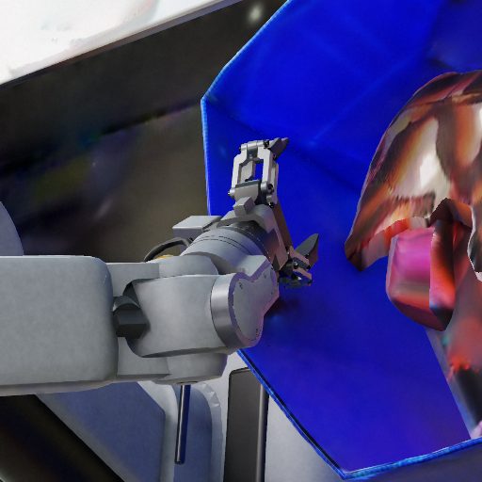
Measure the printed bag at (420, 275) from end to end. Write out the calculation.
Physical size ≈ 10.4 cm
Opposite edges: (418, 323), (424, 227)
Size in pixels = √((424 - 418)² + (323 - 227)²) = 96 px
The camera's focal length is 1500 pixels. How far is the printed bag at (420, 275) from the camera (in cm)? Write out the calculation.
Distance = focal length × physical size / size in pixels = 1500 × 10.4 / 96 = 162.5 cm
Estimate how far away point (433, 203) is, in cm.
159.7
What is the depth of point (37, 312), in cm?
106.9
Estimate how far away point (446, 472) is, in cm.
130.3
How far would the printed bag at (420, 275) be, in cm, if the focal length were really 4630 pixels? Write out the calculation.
Distance = focal length × physical size / size in pixels = 4630 × 10.4 / 96 = 501.6 cm
